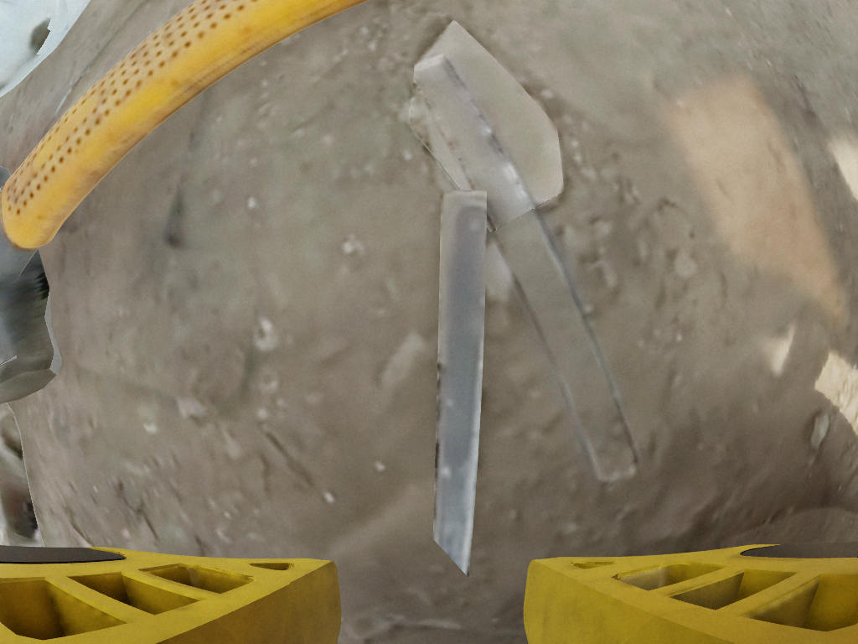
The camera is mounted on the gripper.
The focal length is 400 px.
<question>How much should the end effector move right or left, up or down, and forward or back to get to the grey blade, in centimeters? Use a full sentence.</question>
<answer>In the end effector's own frame, reaching the grey blade takes a move of 0.8 centimeters right, 4.8 centimeters up and 4.0 centimeters forward.</answer>
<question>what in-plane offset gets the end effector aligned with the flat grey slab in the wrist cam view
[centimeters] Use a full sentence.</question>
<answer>Lining the jaws up with the flat grey slab requires a translation of 0.6 centimeters right and 10.2 centimeters up.</answer>
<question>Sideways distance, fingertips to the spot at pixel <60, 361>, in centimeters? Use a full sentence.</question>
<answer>The left/right displacement of the spot at pixel <60, 361> relative to the tool tip is 14.3 centimeters left.</answer>
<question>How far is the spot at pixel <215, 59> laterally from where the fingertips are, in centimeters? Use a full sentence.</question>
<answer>The lateral move that lines the hand up with the spot at pixel <215, 59> is 5.8 centimeters left.</answer>
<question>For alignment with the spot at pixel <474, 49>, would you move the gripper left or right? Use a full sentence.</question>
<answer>With the gripper as reference, the spot at pixel <474, 49> sits to the right.</answer>
